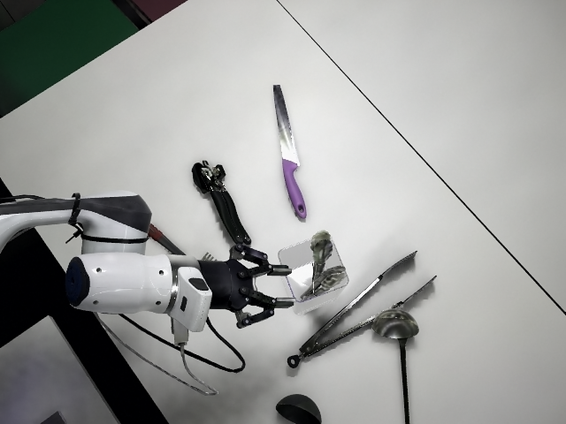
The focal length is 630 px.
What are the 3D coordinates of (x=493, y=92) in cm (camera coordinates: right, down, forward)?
(47.7, -27.2, 144.1)

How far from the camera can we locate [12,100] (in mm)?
1740

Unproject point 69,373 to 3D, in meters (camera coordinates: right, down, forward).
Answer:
(-0.413, 0.312, 1.226)

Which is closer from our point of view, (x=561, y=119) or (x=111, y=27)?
(x=561, y=119)

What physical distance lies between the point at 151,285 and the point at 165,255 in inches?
2.25

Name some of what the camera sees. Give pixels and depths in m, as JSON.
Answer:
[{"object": "metal ladle", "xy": [405, 327], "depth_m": 1.257}, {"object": "black plastic ladle", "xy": [298, 404], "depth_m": 1.140}]

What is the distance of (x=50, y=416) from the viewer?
1.187 meters

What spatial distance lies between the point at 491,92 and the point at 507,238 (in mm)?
345

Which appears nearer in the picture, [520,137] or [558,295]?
[558,295]

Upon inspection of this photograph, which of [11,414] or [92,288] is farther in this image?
[11,414]

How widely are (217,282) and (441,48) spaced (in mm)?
861

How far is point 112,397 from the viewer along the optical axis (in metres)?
1.835

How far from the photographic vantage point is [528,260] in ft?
4.317

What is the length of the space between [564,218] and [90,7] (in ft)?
4.602

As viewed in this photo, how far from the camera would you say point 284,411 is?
1.210 metres

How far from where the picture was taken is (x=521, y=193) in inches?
53.68

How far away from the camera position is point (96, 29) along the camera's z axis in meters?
1.821

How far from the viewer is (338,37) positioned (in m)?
1.485
